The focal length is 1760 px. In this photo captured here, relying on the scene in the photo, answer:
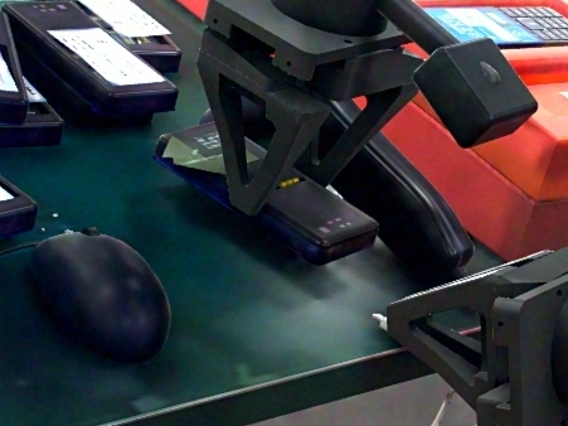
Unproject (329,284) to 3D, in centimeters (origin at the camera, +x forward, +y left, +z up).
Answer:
(85.0, -2.2, -3.4)

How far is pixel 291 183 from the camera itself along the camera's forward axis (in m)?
0.860

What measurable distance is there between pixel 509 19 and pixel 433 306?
281 mm

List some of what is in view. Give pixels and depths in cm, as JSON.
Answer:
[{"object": "black phone", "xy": [312, 206], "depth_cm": 84.5}]

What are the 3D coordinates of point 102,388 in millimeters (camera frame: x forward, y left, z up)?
(725, 74, -72)

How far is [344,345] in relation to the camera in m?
0.803

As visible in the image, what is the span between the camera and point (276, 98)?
0.782 meters

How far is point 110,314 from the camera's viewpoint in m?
0.740

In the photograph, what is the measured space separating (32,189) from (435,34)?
0.712 feet

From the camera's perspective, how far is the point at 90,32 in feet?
3.185

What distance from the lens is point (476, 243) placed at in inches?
36.57

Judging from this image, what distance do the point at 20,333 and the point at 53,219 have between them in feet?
0.336

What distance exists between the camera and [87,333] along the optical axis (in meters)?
0.741

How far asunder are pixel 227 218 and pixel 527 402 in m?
0.221

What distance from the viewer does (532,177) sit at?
0.891 m
